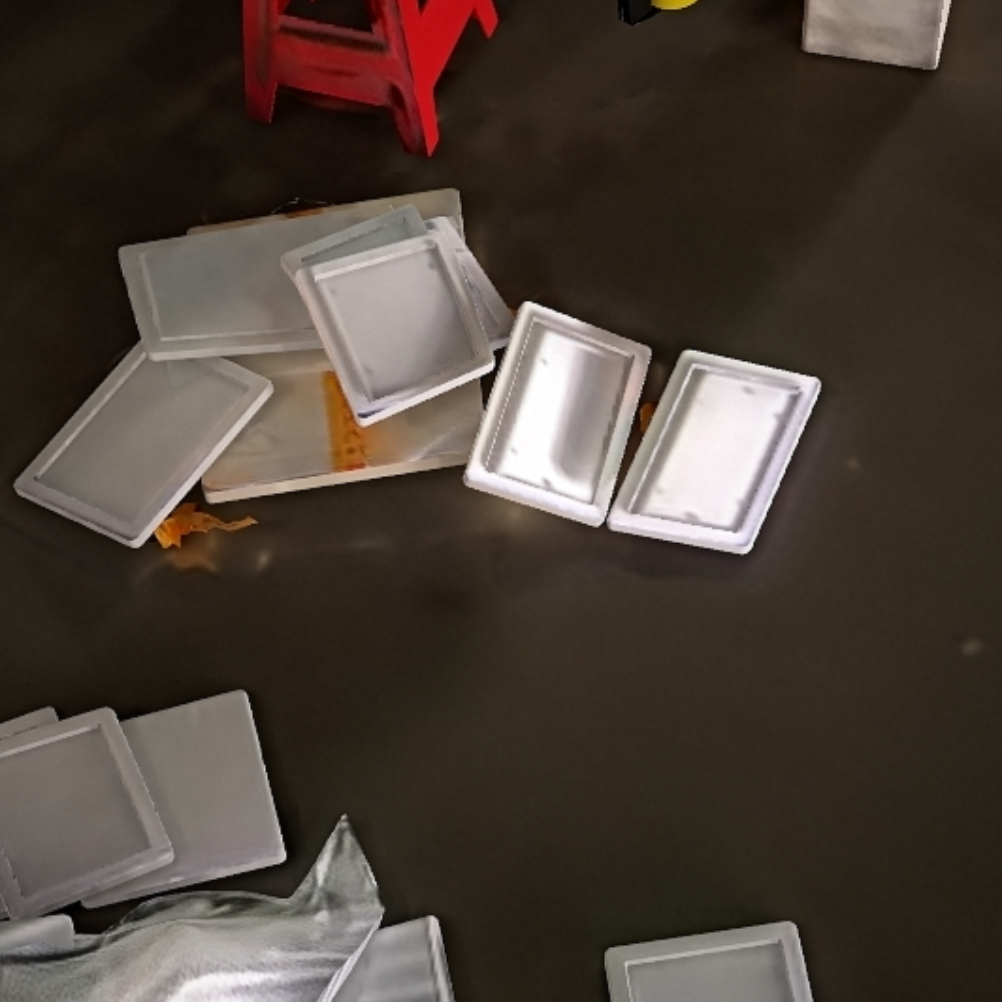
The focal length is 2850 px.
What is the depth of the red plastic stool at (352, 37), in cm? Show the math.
Physical span ≈ 34.7 cm
Opposite edges: (244, 37), (457, 37)
Apparent span = 457 − 244 = 213 px
Distance from the camera = focal length × physical span ÷ apparent span = 2850 × 34.7 ÷ 213 = 464.3 cm
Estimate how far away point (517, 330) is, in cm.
433.1
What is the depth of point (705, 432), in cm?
432.2
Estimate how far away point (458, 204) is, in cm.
456.5
